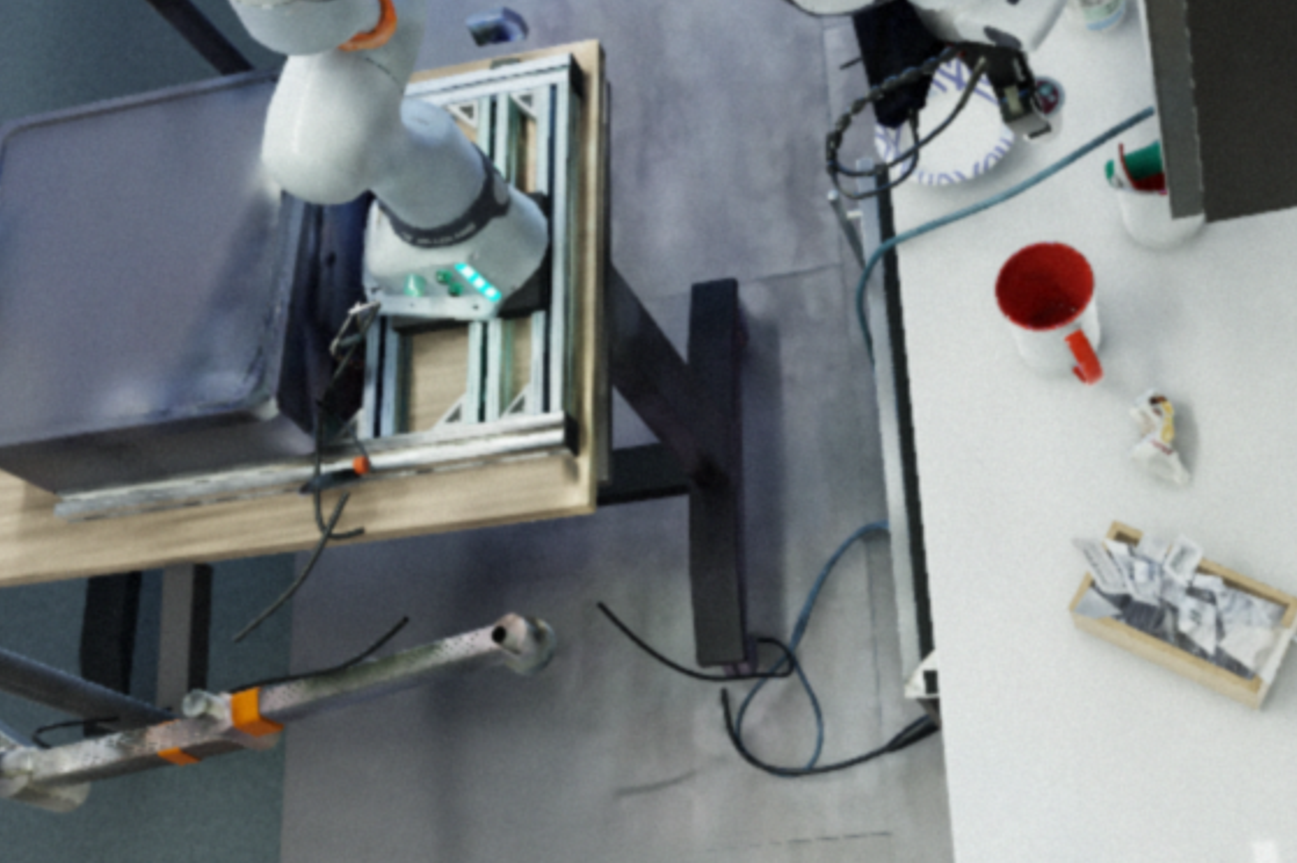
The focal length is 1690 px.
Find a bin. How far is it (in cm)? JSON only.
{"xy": [172, 302], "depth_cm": 185.3}
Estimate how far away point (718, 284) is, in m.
2.624
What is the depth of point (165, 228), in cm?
190.0
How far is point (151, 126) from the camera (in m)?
1.972
